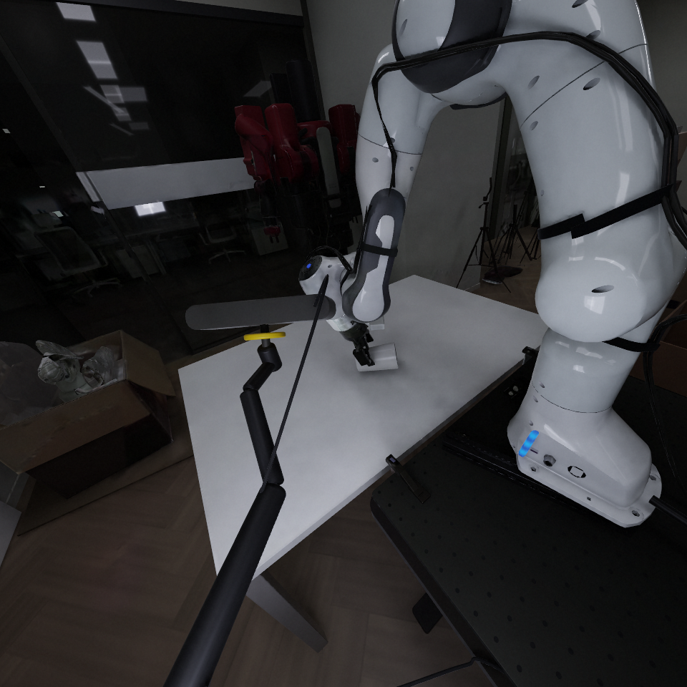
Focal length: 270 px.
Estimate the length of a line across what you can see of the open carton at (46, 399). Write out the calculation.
Physical size ~ 77.5 cm
Edges: (45, 341), (48, 487)
Size in pixels = sqrt((48 - 45)**2 + (487 - 341)**2) = 146 px
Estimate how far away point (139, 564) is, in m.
1.139
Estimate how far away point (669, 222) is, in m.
0.230
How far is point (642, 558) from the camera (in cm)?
38.8
